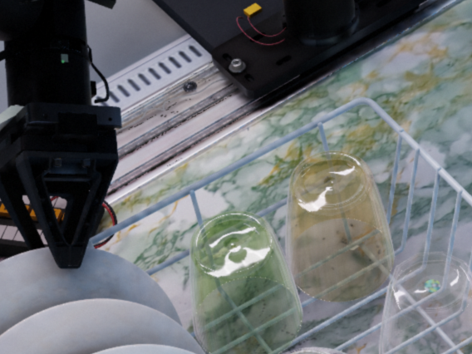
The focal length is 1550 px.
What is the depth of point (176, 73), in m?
1.388
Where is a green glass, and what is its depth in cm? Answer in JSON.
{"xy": [253, 294], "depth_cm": 108.3}
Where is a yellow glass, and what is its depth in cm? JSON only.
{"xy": [356, 243], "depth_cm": 111.9}
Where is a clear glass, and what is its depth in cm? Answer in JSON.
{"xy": [425, 290], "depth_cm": 104.3}
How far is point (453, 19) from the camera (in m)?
1.393
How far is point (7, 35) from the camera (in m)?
1.024
